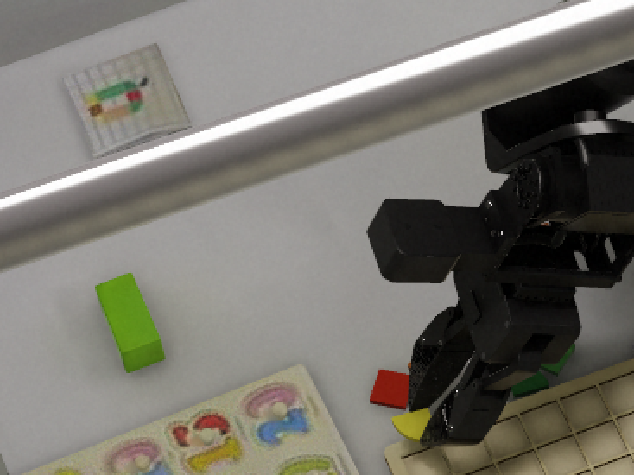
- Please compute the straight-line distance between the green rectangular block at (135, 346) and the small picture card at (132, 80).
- 0.26 meters
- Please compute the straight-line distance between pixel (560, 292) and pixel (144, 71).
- 0.51 meters
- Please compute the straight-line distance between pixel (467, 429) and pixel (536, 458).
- 0.11 meters
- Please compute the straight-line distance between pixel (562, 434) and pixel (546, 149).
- 0.32 meters
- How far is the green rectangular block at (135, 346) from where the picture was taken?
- 2.36 meters
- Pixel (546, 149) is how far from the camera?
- 2.07 meters
